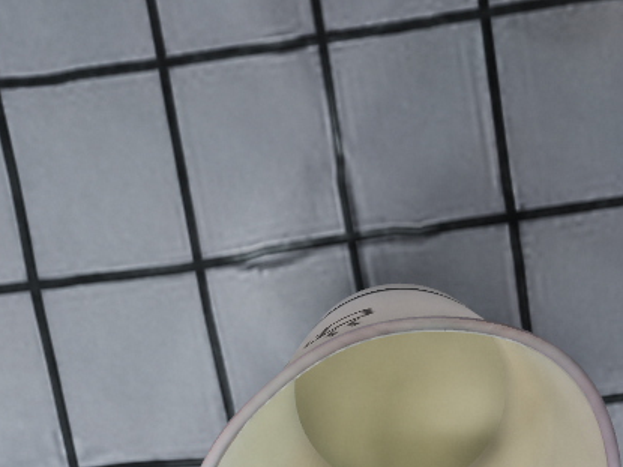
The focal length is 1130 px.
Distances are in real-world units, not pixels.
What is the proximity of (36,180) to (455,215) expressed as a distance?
3.90 inches

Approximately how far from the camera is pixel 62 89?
266 millimetres

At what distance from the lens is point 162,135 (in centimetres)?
26.8

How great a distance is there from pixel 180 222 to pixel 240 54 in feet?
0.138

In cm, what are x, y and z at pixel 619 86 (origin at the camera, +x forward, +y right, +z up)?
(26.0, 7.1, 3.4)

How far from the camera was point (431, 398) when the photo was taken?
0.269 meters

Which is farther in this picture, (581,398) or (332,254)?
(332,254)

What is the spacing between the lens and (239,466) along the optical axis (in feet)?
0.722

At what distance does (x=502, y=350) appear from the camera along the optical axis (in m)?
0.261

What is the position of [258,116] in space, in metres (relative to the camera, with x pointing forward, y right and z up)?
(0.266, -0.012, 0.027)

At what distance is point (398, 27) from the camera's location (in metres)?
0.261

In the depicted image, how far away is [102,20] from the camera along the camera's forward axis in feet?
0.866

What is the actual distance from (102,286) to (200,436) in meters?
0.044

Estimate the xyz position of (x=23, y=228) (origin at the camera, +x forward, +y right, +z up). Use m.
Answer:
(0.271, -0.068, 0.001)

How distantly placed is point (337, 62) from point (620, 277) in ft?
0.277

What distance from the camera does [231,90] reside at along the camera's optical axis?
10.44 inches

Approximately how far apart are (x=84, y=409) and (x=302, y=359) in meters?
0.108

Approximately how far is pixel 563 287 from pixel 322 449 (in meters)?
0.070

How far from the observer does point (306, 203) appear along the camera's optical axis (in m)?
0.269
